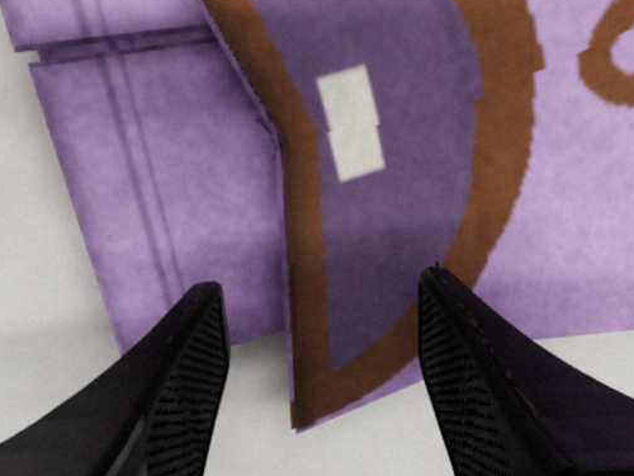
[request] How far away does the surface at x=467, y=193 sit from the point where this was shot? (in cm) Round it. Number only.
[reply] 14
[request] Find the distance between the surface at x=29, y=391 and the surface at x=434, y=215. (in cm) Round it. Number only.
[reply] 12
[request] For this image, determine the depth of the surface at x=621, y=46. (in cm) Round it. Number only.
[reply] 12
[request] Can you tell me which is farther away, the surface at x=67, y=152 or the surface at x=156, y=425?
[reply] surface at x=67, y=152
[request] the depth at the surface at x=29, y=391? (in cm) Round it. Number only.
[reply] 14
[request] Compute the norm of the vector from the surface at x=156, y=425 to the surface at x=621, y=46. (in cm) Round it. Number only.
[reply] 12
